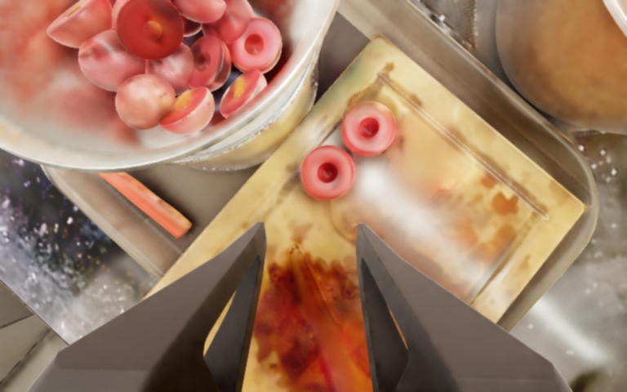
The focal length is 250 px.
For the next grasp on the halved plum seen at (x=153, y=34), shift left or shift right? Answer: Left
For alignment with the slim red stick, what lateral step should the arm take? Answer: 0.134 m left
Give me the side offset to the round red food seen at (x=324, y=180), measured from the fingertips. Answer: 0.007 m right
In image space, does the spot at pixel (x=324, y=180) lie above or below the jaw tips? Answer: Above
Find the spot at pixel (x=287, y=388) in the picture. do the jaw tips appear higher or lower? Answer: Higher
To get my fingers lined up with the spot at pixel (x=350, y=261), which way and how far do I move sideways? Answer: 0.026 m right
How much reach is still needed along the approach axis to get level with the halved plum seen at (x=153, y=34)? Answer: 0.079 m
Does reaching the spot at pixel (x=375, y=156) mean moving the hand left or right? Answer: Right
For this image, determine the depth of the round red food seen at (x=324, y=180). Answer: 0.168 m
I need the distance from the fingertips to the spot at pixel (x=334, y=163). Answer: 0.059 m
